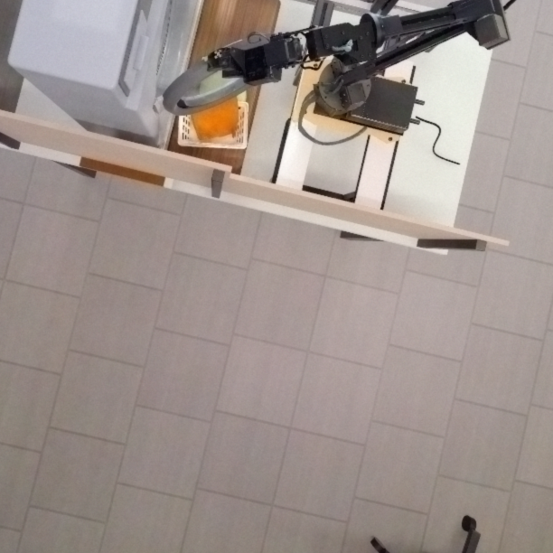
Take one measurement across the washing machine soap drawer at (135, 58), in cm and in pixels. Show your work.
Physical size ≈ 10.4 cm
Edge pixels: (128, 89), (146, 19)
Size in the image = √((146 − 128)² + (89 − 19)²) = 72 px
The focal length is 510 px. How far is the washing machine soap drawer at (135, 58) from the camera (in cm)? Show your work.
Distance = focal length × physical size ÷ size in the image = 510 × 10.4 ÷ 72 = 73.7 cm
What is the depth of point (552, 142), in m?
2.054
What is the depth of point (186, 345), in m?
1.979
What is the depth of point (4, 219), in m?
1.973
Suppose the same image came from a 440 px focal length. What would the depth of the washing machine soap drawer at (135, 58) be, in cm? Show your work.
Distance = focal length × physical size ÷ size in the image = 440 × 10.4 ÷ 72 = 63.6 cm
